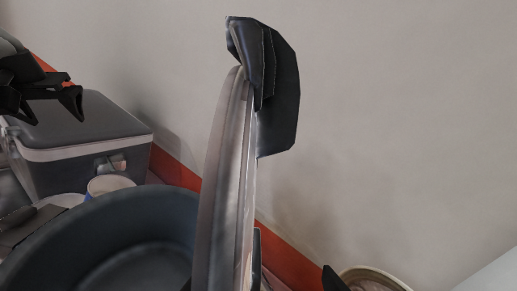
Operator: Is it a move to the right to line the TCP up with the point at (x=288, y=61)? Return JSON.
Robot: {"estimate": true}
Operator: In the wrist camera image, does the gripper need to move up or down to point straight at the point at (x=245, y=27)? Return JSON.
Robot: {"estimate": "up"}
Operator: Does the point at (x=249, y=36) lie closer than 33 cm to the tips of the claw? Return JSON.
Robot: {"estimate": true}
Operator: The point at (x=288, y=61) — how far ahead of the fingertips along the approach axis in cm? Roughly is fine. Return JSON.
Robot: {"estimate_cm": 11}
Operator: Is the point at (x=245, y=27) on the left or right of the gripper as seen in the photo? Return JSON.
Robot: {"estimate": "left"}
